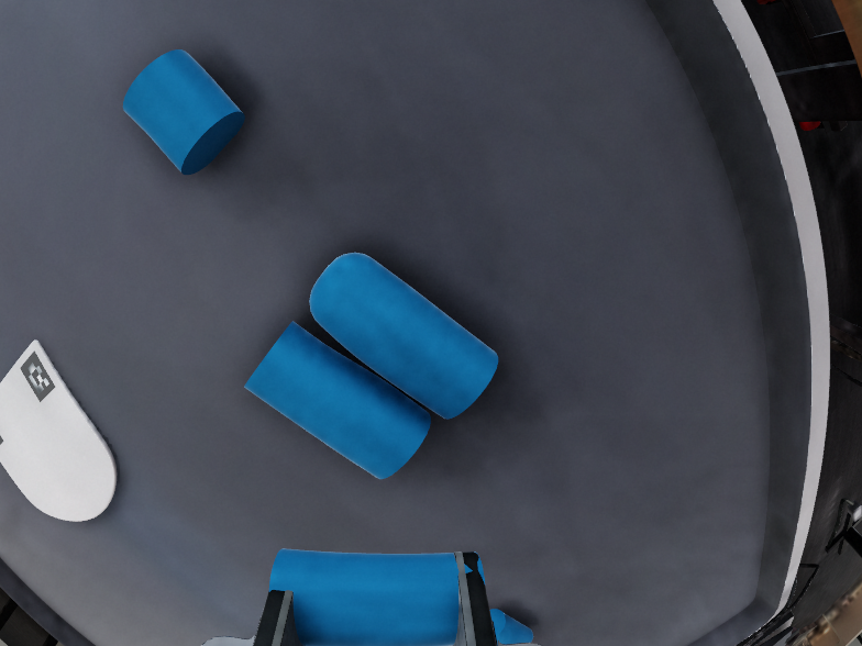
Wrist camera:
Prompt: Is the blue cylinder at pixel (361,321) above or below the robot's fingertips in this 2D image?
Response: above

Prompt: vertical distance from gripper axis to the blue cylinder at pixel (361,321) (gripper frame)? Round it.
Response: 2 in up

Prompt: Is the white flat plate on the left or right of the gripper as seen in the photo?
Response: left

